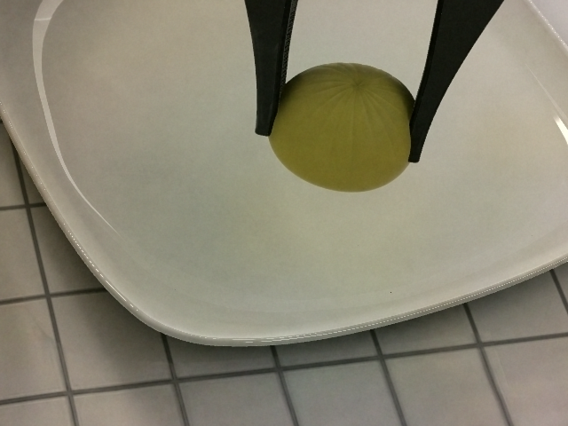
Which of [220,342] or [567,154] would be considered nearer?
[220,342]

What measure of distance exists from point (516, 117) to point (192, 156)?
139mm

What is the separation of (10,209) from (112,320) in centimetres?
6.9

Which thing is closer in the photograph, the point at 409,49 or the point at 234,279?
the point at 234,279

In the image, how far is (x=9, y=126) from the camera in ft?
2.887

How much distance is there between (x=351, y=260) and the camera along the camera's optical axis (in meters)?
0.872

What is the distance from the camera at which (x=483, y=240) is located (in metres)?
0.886

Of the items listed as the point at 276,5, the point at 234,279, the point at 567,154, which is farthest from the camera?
the point at 567,154

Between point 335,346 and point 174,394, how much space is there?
0.217 ft

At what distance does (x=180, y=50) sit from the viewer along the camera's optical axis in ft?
3.089

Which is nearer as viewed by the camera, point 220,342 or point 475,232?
point 220,342

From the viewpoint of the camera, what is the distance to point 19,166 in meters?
0.896

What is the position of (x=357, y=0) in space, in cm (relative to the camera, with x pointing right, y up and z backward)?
(3.2, 9.2, -97.4)

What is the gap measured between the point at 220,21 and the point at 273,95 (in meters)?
0.151

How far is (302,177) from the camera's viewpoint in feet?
2.670

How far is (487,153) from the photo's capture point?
0.920 metres

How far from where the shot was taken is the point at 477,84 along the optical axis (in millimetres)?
946

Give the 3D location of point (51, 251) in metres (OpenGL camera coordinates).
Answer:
(-0.090, -0.015, -0.867)

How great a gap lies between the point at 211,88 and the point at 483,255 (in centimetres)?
13.7

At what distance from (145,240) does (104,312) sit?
0.120 ft

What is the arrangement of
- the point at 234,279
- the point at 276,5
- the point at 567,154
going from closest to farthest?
the point at 276,5 → the point at 234,279 → the point at 567,154

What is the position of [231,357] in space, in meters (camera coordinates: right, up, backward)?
(-0.020, -0.054, -0.841)

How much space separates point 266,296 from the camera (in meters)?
0.854
